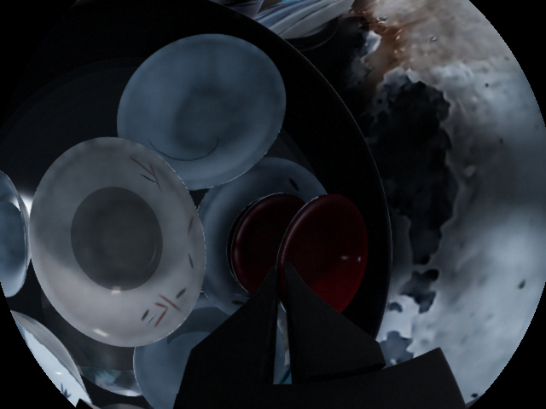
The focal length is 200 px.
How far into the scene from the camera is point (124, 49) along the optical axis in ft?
0.358

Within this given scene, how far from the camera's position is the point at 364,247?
0.150 metres

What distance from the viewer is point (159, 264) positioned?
0.145 meters

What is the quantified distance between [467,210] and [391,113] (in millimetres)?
160

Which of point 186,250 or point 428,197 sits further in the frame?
point 428,197

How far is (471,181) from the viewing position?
12.7cm

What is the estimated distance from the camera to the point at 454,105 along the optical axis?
0.438 ft

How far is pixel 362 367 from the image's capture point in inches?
1.15

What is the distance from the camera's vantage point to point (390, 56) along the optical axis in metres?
0.198

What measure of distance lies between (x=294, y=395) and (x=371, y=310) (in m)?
0.255

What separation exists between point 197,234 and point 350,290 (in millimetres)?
126

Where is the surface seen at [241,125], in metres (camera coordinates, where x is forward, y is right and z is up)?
(0.174, -0.030, 0.075)

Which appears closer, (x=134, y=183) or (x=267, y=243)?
(x=134, y=183)

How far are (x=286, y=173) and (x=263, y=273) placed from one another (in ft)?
0.331

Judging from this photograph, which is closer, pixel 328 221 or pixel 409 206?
pixel 328 221

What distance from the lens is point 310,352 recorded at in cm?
3.6

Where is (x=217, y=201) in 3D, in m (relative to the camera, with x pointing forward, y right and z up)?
(0.157, -0.046, 0.002)
